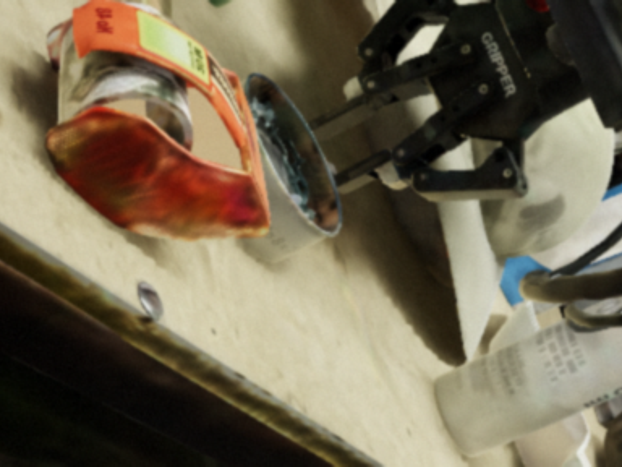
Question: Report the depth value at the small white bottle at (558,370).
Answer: Along the camera's viewing axis, the small white bottle at (558,370) is 74.2 cm out.

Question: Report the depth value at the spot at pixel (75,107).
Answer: Along the camera's viewing axis, the spot at pixel (75,107) is 47.1 cm out.

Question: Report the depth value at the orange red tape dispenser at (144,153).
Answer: Along the camera's viewing axis, the orange red tape dispenser at (144,153) is 48.1 cm out.

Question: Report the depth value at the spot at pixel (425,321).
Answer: Along the camera's viewing axis, the spot at pixel (425,321) is 83.3 cm out.

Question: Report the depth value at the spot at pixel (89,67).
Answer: Along the camera's viewing axis, the spot at pixel (89,67) is 47.8 cm out.

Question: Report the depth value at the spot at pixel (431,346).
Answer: Along the camera's viewing axis, the spot at pixel (431,346) is 82.1 cm out.

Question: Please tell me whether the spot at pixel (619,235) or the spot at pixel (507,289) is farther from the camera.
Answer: Between the spot at pixel (507,289) and the spot at pixel (619,235), the one that lies farther from the camera is the spot at pixel (507,289).

